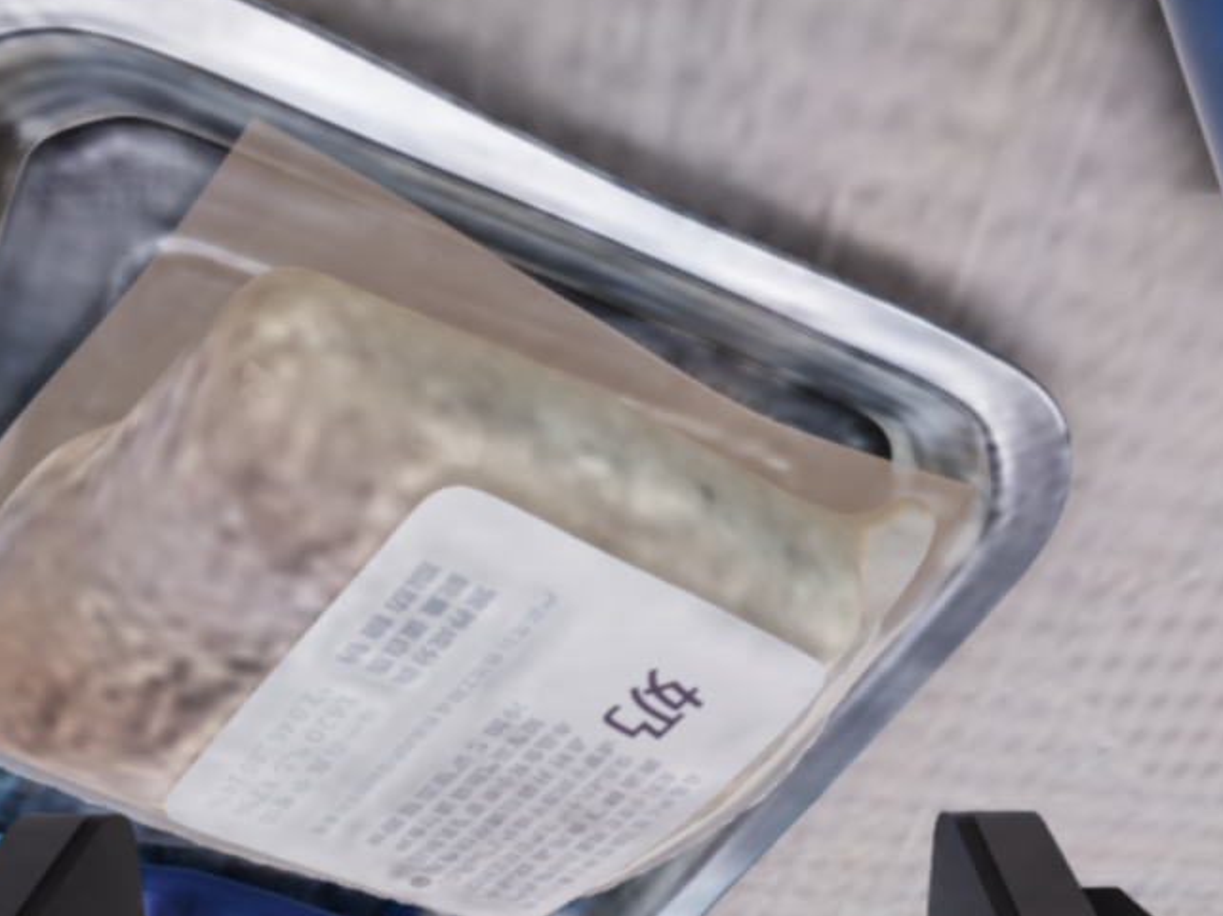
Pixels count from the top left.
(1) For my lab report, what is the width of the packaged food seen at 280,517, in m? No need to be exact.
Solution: About 0.13m, judging by the image.
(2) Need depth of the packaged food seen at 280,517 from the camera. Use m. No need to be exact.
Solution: Maybe 0.13m.
